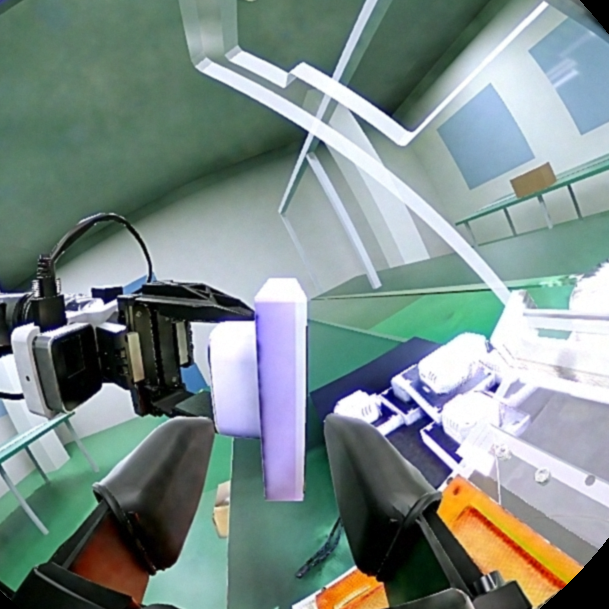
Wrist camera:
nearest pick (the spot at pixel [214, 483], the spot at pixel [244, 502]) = spot at pixel [244, 502]
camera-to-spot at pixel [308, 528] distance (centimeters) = 25
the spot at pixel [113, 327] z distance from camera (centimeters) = 14
